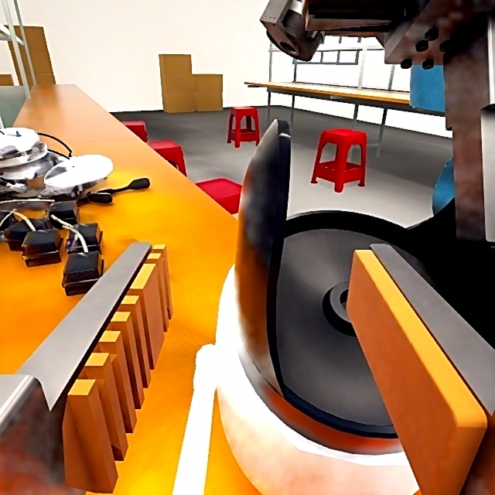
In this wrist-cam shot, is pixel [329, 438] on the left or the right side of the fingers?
Right.
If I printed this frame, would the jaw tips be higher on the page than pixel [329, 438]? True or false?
True.
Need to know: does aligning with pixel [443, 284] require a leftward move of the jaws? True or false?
False.
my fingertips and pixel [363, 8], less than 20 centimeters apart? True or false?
True.
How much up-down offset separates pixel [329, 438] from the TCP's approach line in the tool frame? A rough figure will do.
Down: 6 centimeters.
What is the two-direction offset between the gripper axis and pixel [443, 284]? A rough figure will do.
Right: 8 centimeters / down: 4 centimeters.
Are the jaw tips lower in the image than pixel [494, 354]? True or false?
False.
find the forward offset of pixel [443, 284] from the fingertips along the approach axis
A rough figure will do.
7 centimeters.
